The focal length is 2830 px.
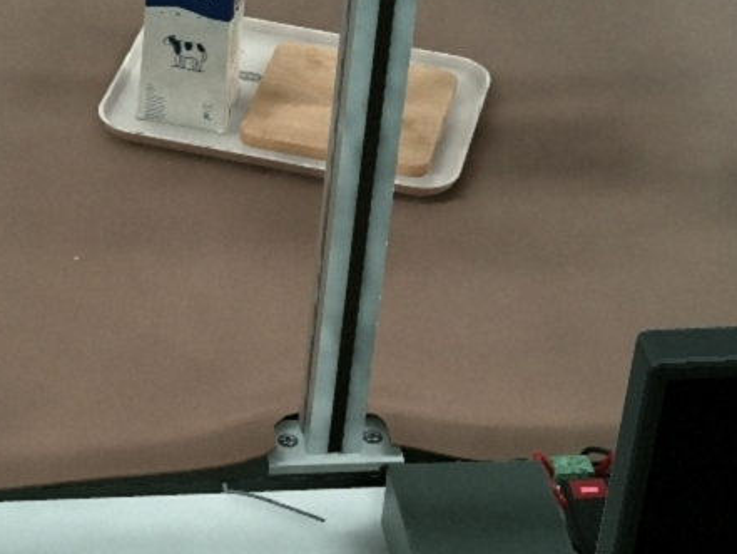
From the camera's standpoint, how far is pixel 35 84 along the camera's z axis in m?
2.40

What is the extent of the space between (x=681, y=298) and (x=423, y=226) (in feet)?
0.70

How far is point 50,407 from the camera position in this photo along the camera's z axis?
80.33 inches

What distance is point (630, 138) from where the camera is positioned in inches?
95.54

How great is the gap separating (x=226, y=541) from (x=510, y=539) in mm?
200

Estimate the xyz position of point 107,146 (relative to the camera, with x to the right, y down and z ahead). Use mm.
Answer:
(-216, -108, 2334)

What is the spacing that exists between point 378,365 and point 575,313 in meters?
0.18

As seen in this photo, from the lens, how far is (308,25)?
2.53m

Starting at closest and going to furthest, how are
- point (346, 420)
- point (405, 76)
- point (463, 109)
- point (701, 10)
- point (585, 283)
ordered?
1. point (405, 76)
2. point (346, 420)
3. point (585, 283)
4. point (463, 109)
5. point (701, 10)

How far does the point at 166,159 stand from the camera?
2.33m

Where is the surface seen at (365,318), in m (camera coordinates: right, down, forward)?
(-0.002, 0.029, 1.955)

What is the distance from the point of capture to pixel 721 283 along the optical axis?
225.8 centimetres

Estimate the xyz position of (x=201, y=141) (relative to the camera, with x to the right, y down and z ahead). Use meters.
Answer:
(-0.139, -0.113, 2.348)

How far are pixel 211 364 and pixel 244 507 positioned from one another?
16.1 cm

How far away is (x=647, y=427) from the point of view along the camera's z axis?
1367mm

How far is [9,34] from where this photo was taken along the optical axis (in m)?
2.47

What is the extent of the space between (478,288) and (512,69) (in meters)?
0.35

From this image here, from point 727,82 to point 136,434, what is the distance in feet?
2.46

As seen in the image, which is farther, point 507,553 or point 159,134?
point 159,134

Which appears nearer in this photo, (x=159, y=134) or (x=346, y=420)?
(x=346, y=420)

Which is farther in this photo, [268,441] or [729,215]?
[729,215]

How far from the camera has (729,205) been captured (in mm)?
2355

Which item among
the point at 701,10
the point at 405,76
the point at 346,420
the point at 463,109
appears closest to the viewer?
the point at 405,76
